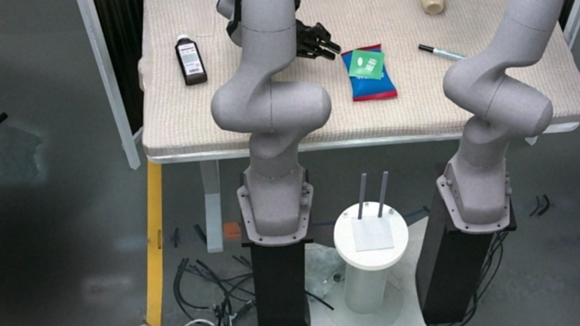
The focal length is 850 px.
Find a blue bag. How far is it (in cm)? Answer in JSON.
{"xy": [367, 87], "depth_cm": 228.8}
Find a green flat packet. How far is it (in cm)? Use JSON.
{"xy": [362, 68], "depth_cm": 231.4}
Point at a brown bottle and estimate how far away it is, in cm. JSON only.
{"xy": [185, 60], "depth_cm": 230.0}
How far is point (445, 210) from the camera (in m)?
2.098
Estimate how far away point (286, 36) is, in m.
1.710
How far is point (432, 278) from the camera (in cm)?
242.6
